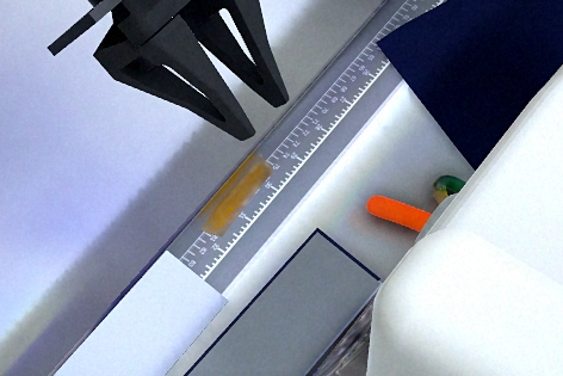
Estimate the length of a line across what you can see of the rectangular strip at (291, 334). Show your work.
True span ≈ 5.0 cm
Opposite edges: (252, 299), (317, 358)
Apparent span = √((317 − 252)² + (358 − 299)²) = 88 px
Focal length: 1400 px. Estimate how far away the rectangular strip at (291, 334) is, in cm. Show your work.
Distance = focal length × true span ÷ apparent span = 1400 × 5.0 ÷ 88 = 79.5 cm
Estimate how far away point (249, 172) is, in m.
0.816
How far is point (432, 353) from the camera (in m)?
0.491
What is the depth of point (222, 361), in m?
0.740
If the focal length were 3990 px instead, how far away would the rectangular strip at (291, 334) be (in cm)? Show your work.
Distance = focal length × true span ÷ apparent span = 3990 × 5.0 ÷ 88 = 226.7 cm
